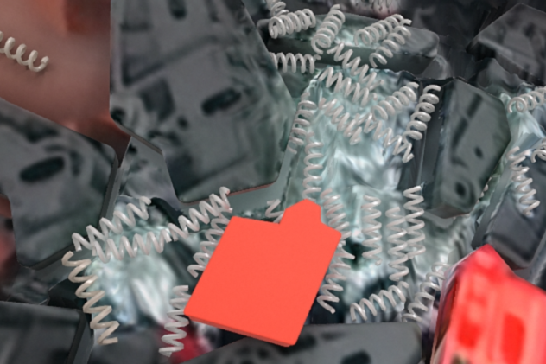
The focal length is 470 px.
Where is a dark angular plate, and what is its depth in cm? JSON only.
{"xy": [459, 130], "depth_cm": 15.8}
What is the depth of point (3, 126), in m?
0.138
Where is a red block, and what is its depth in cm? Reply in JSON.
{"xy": [250, 300], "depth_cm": 12.2}
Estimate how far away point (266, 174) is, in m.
0.142
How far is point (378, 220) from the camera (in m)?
0.154
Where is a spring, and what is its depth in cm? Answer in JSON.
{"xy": [363, 80], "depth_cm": 16.0}
